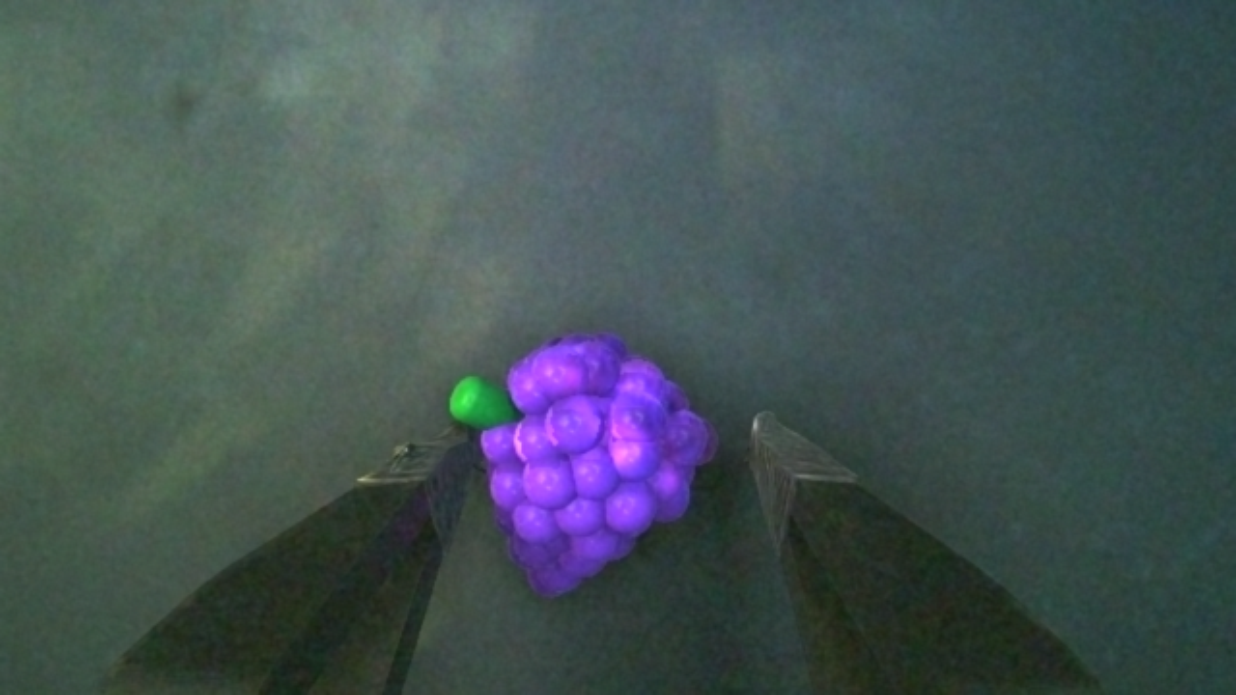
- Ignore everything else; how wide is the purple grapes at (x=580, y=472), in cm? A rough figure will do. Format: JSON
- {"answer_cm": 5}
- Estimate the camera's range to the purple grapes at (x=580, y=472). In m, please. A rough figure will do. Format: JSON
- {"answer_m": 0.12}
